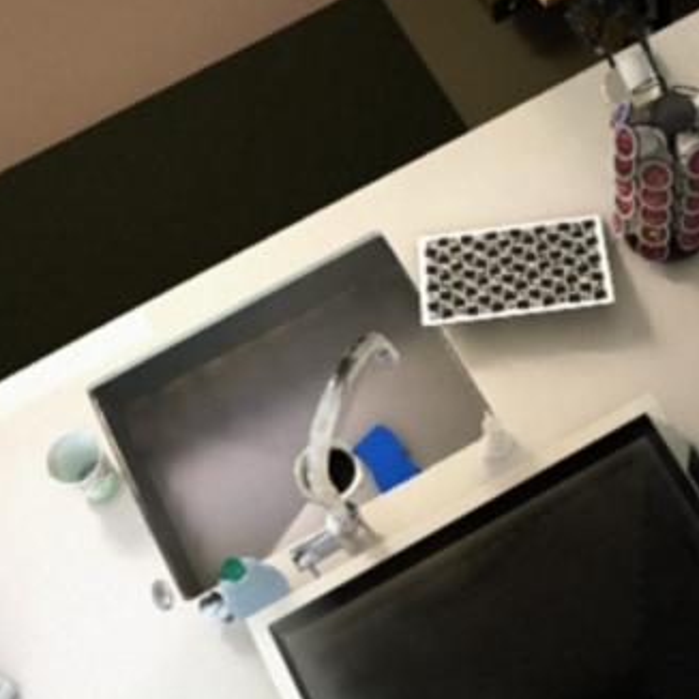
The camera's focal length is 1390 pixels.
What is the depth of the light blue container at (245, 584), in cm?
187.7
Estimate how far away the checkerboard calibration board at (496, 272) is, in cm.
220.8
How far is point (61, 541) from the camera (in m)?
2.147
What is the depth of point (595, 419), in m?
2.134
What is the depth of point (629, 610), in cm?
200.8
